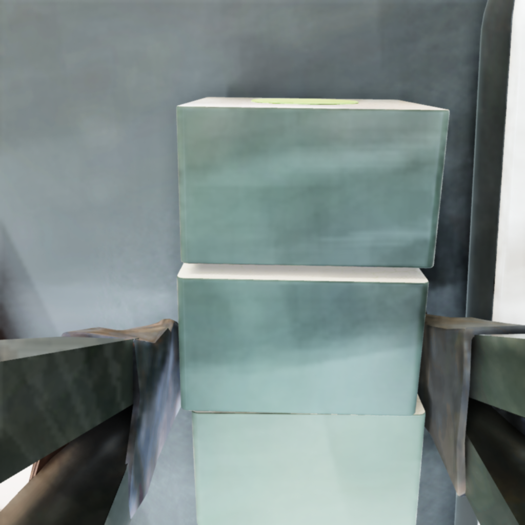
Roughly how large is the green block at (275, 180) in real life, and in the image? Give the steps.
True size ≈ 3.6 cm
Edge pixels: (178, 179), (441, 184)
Size in pixels = √((441 - 178)² + (184 - 179)²) = 263 px
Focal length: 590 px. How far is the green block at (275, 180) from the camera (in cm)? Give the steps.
Depth = focal length × true size / size in pixels = 590 × 3.6 / 263 = 8.1 cm
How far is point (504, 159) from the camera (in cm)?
8.8
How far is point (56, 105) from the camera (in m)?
0.12
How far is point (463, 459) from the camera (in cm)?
8.4
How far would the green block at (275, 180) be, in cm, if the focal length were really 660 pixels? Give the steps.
Depth = focal length × true size / size in pixels = 660 × 3.6 / 263 = 9.0 cm
